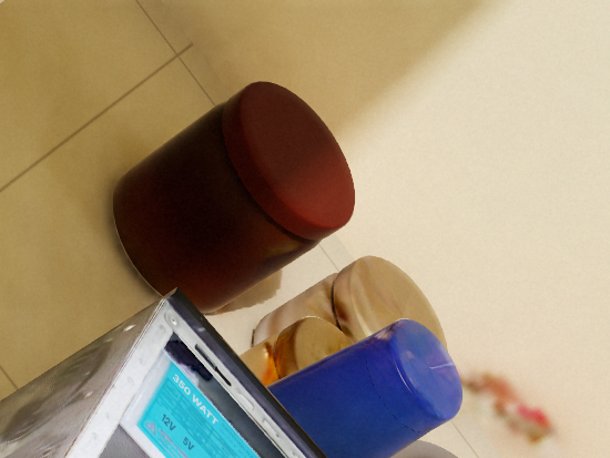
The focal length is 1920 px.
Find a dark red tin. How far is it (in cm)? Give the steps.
Position in the image: (212, 227)
Edges: (156, 148), (251, 288)
Span in pixels = √((251 − 156)² + (288 − 148)²) = 169 px
Physical span ≈ 11.8 cm
Depth = focal length × physical span ÷ span in pixels = 1920 × 11.8 ÷ 169 = 134.1 cm
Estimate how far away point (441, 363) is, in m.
1.164
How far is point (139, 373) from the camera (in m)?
0.982
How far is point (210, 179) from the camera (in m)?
1.288
